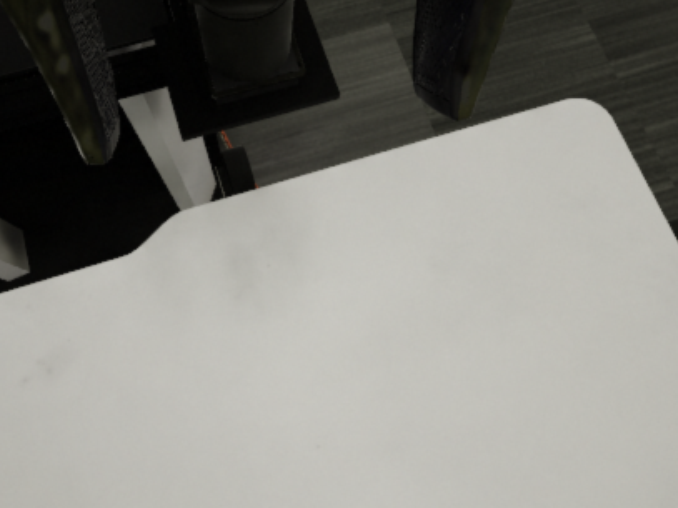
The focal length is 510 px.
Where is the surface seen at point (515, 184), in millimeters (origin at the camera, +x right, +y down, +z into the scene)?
(150, -62, 475)

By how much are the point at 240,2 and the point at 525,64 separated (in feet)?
4.047

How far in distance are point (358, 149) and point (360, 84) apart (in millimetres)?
179

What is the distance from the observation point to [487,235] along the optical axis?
0.461 metres

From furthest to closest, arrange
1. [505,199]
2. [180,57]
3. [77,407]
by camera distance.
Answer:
[505,199], [180,57], [77,407]

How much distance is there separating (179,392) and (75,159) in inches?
22.12

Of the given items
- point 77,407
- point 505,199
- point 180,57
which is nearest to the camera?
point 77,407

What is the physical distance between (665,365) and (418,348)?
0.644 feet

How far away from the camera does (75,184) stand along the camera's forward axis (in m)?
0.869

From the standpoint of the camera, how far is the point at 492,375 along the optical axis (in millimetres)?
436

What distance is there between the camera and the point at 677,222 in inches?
52.71

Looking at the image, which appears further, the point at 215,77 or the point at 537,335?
the point at 537,335

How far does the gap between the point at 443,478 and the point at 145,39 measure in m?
0.465

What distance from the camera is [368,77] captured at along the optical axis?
51.94 inches

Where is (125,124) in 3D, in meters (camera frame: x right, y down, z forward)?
(-0.330, -0.199, 0.742)

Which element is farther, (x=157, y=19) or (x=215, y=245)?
(x=157, y=19)

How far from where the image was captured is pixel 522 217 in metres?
0.469

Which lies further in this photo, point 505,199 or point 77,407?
point 505,199

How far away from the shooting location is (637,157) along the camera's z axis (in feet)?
4.477

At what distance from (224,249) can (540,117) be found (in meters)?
0.310

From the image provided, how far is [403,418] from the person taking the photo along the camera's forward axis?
16.49 inches

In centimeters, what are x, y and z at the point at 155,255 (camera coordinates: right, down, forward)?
(-15.7, 0.2, 41.8)

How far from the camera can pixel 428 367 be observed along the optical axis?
1.411ft
